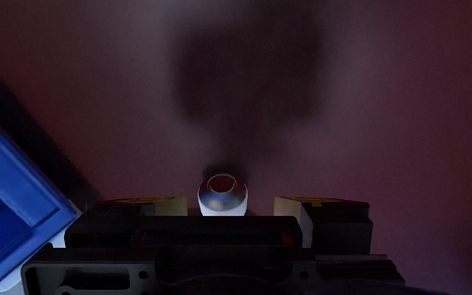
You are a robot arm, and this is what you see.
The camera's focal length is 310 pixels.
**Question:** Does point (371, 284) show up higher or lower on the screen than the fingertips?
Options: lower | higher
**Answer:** lower

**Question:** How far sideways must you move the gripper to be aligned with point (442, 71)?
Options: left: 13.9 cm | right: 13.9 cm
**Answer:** right: 13.9 cm

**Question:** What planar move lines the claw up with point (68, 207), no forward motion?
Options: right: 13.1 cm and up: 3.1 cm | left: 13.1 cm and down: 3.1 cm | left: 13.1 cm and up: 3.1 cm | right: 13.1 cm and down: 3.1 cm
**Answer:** left: 13.1 cm and down: 3.1 cm

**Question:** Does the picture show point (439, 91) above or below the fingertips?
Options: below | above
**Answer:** above

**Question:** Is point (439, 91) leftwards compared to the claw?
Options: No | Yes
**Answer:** No

